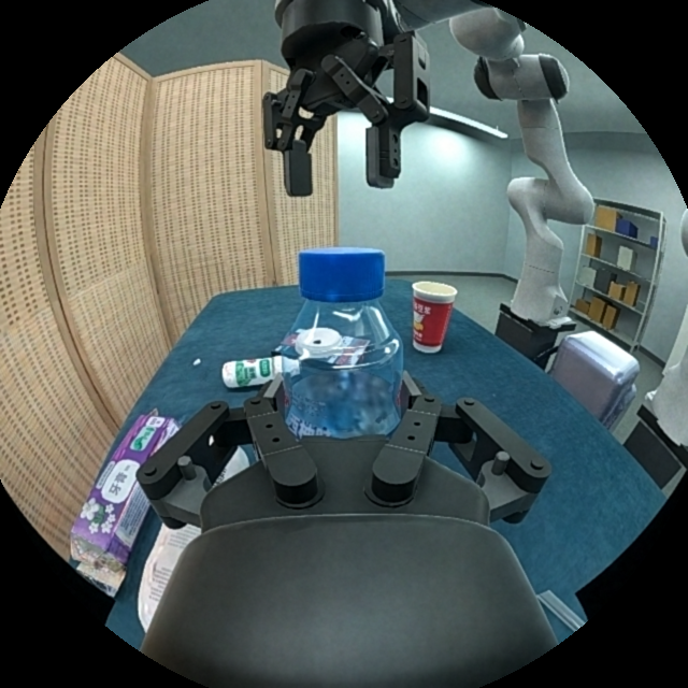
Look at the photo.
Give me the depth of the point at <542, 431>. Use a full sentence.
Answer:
The camera sees the point at <542, 431> at a depth of 10.1 in.
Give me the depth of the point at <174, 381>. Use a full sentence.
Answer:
The camera sees the point at <174, 381> at a depth of 14.5 in.
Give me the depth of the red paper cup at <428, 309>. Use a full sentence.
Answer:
The camera sees the red paper cup at <428, 309> at a depth of 15.8 in.
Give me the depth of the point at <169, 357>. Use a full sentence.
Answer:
The camera sees the point at <169, 357> at a depth of 17.2 in.
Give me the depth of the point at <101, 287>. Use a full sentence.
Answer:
The camera sees the point at <101, 287> at a depth of 19.8 in.
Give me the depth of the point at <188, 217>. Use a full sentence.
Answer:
The camera sees the point at <188, 217> at a depth of 30.6 in.
